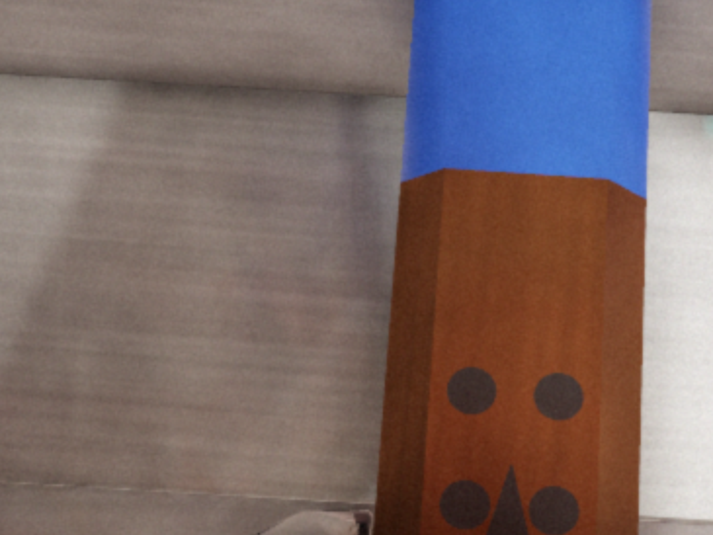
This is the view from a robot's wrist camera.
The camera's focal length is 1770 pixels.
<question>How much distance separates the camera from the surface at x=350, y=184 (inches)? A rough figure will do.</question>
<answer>6 inches</answer>
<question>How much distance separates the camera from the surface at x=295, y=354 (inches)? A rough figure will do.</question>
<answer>6 inches</answer>
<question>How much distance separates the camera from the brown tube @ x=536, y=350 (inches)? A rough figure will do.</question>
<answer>5 inches</answer>
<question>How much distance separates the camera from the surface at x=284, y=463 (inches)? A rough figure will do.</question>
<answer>6 inches</answer>
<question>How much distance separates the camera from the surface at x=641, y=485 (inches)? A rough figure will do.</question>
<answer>6 inches</answer>
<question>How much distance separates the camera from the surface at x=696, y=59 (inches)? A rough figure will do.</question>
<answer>5 inches</answer>
